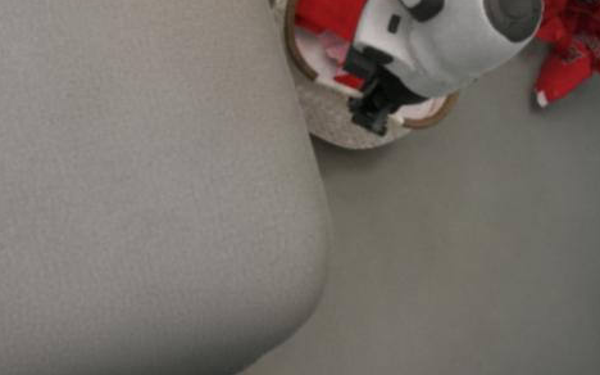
- Estimate the distance from the camera to the spot at pixel (454, 249).
[A] 1.14 m
[B] 2.02 m
- B
- Which is further into the scene, the spot at pixel (555, 197) or the spot at pixel (110, 231)?
[A] the spot at pixel (555, 197)
[B] the spot at pixel (110, 231)
- A
- The spot at pixel (58, 204) is how far from the camera?
[A] 0.74 m
[B] 1.42 m
[C] 0.39 m
- B
